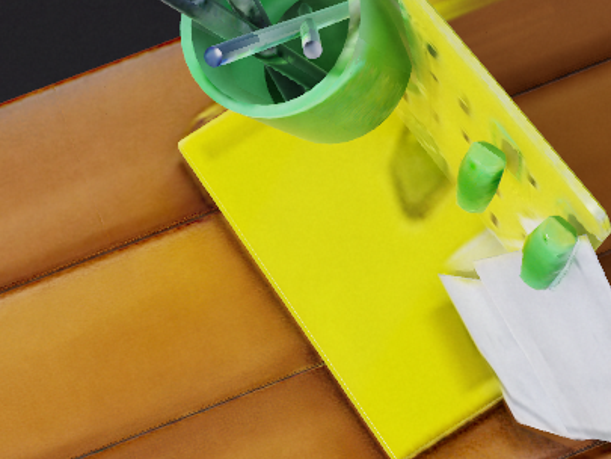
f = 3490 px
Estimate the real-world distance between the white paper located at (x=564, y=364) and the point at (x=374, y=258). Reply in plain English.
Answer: About 13 centimeters apart.
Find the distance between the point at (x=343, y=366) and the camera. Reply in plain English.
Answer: Close to 144 centimeters.
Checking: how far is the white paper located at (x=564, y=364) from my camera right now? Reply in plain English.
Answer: 135 centimeters, roughly.
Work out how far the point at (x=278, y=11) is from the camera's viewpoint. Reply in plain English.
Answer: 139 centimeters or so.
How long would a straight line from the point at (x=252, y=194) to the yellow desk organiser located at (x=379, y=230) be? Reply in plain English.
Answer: Straight line: 6 centimeters.
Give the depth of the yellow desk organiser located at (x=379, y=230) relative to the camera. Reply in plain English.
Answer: 145 centimeters.
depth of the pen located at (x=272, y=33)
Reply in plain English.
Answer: It's roughly 131 centimeters from the lens.
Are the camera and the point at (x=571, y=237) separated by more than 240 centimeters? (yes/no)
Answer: no
